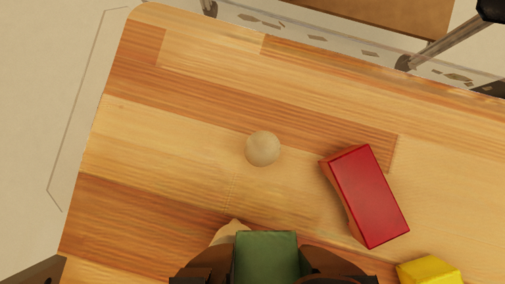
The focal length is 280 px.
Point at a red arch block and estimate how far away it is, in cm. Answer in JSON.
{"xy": [383, 226], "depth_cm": 17.5}
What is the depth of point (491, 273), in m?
0.201
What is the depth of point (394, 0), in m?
0.591
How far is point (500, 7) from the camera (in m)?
0.238
